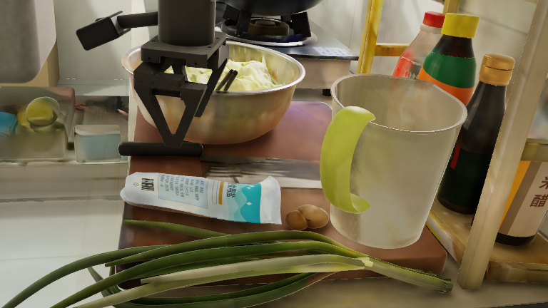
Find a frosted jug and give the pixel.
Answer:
[387,132]

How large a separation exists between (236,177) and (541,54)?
38.3 centimetres

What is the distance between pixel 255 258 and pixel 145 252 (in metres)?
0.106

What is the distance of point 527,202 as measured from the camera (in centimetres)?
61.8

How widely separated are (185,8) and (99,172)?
5.775 ft

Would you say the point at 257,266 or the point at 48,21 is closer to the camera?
the point at 257,266

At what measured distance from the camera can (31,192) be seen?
2.145 metres

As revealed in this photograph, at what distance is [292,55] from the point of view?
3.447 ft

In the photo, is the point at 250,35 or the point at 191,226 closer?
the point at 191,226

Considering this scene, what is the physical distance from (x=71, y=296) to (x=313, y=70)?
2.314ft

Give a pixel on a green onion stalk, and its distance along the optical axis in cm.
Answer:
(190,230), 58.2 cm

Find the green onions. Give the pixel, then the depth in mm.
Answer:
[200, 254], 525 mm

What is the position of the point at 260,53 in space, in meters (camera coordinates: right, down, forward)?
(-0.024, -0.171, 0.953)

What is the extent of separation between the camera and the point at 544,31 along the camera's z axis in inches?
18.73

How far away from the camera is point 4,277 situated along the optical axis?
1.719m

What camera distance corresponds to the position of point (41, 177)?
6.981 feet

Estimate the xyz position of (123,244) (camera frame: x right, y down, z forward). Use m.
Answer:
(-0.153, 0.092, 0.568)

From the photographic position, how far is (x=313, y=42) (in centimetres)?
113.7

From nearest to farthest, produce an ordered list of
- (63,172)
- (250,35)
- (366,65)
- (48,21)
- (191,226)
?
(191,226), (48,21), (366,65), (250,35), (63,172)

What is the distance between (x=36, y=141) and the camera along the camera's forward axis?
2115mm
